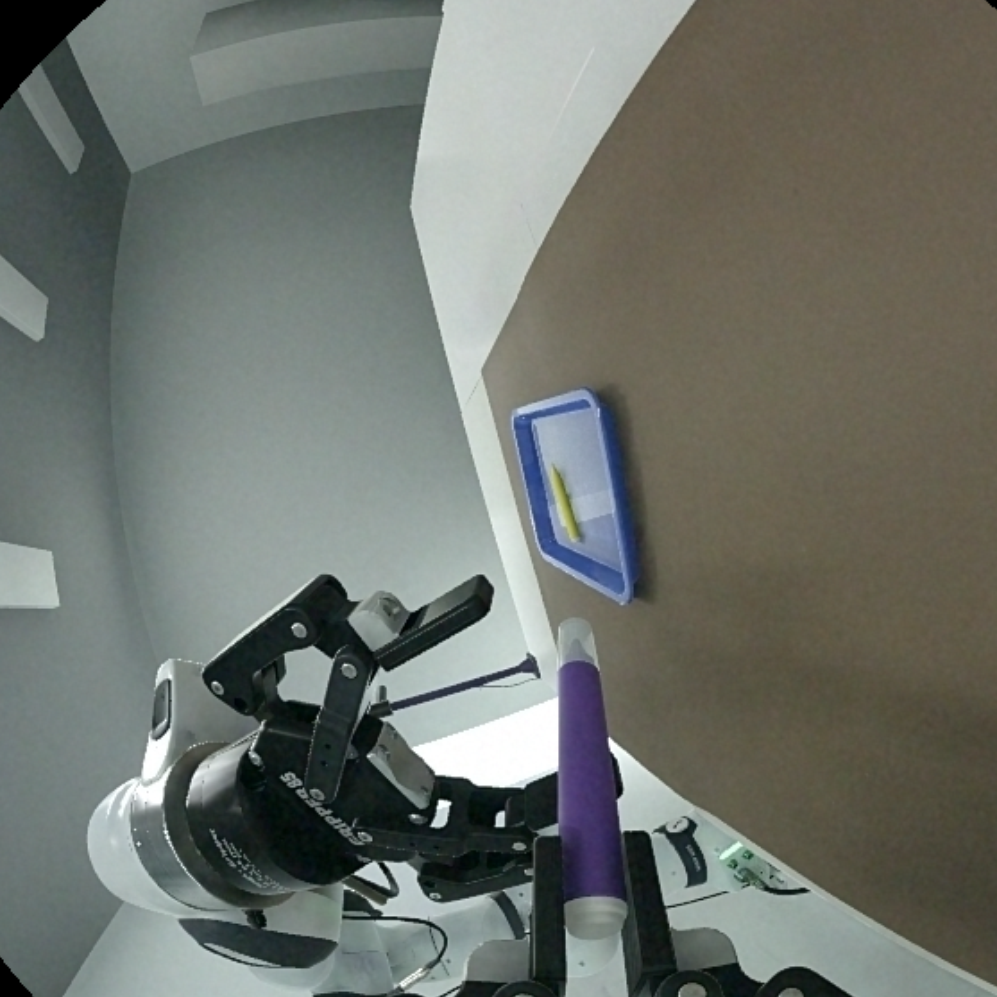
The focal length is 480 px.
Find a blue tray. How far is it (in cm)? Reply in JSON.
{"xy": [548, 428], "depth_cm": 71.9}
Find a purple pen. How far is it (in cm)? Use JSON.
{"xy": [596, 904], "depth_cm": 7.7}
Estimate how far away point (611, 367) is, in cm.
50.1
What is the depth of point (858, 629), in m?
0.279
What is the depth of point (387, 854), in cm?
15.4
